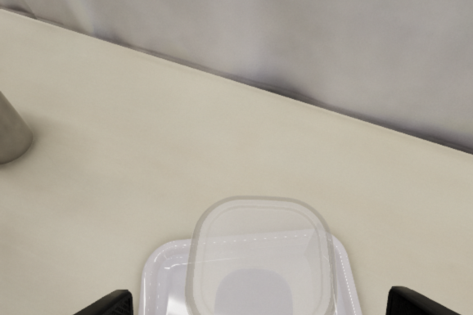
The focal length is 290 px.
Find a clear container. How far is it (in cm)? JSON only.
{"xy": [240, 268], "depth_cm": 11.6}
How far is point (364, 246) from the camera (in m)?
0.300
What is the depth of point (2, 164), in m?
0.324
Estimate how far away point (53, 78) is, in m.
0.394
